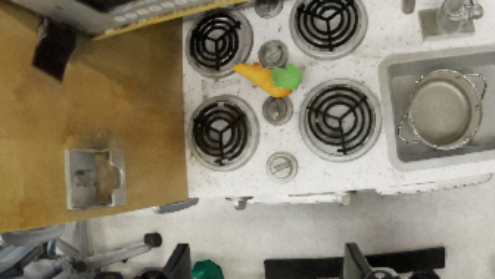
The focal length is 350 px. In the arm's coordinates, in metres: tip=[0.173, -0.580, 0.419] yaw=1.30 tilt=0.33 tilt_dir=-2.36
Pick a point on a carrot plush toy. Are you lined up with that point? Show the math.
Carrot plush toy: at (292, 76)
Spot straight below the gripper: (331, 188)
Offset right in the image ≈ -0.055 m
Offset up in the image ≈ 0.176 m
Image right, in the arm's axes = (cos(yaw), sin(yaw)) = (cos(1.30), sin(1.30)) = (0.267, 0.964)
Image up, in the arm's axes = (-sin(yaw), cos(yaw)) = (-0.964, 0.267)
Move = offset right * image right + offset up * image up = -0.055 * (0.267, 0.964) + 0.176 * (-0.964, 0.267) = (-0.184, -0.006) m
Target = tip + move = (0.173, -0.580) + (-0.184, -0.006) = (-0.011, -0.586) m
Distance to move = sqrt((-0.184)^2 + (-0.006)^2) = 0.184 m
Lined up (within 0.02 m)? 0.184 >= 0.02, so no
